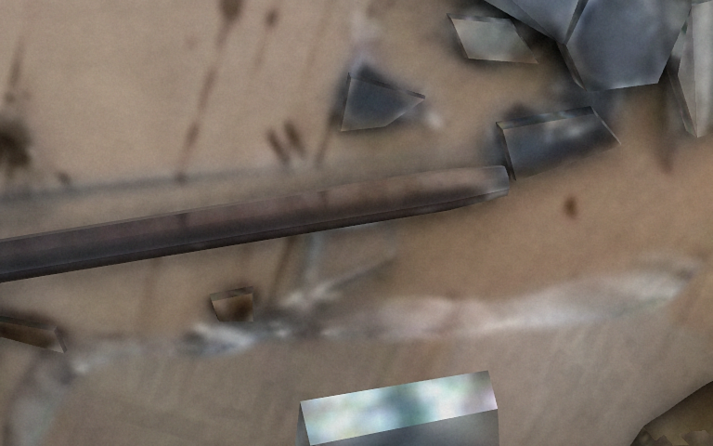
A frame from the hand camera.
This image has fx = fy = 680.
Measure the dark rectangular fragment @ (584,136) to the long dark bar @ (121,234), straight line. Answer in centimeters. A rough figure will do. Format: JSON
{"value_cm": 17}
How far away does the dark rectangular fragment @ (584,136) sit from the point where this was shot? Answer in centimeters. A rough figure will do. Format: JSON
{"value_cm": 25}
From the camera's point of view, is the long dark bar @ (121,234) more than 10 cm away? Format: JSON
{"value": true}
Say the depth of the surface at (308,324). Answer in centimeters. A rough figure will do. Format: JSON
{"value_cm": 28}
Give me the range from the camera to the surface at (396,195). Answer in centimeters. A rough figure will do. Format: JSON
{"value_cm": 25}
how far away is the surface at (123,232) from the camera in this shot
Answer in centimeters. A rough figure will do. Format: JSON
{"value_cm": 24}
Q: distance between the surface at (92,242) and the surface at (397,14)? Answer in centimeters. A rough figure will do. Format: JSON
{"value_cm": 14}
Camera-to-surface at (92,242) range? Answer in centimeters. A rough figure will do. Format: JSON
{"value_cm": 24}
